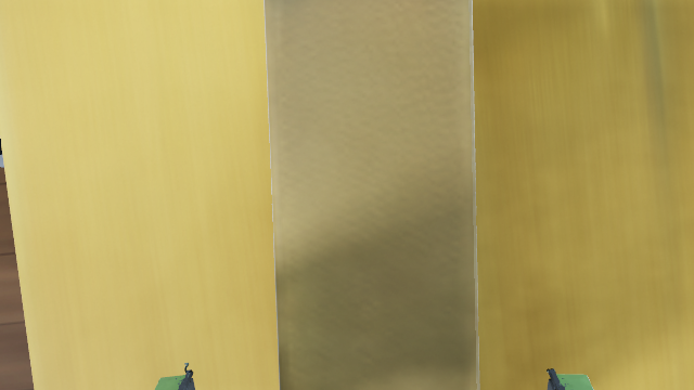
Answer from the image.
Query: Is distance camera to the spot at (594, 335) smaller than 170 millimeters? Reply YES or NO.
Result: NO
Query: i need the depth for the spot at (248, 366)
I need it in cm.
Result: 26.5
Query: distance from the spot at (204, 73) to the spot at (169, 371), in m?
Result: 0.133
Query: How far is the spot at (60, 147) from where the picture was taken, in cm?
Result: 26.0
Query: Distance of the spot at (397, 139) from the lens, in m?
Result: 0.143
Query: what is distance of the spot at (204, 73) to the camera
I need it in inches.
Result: 10.2
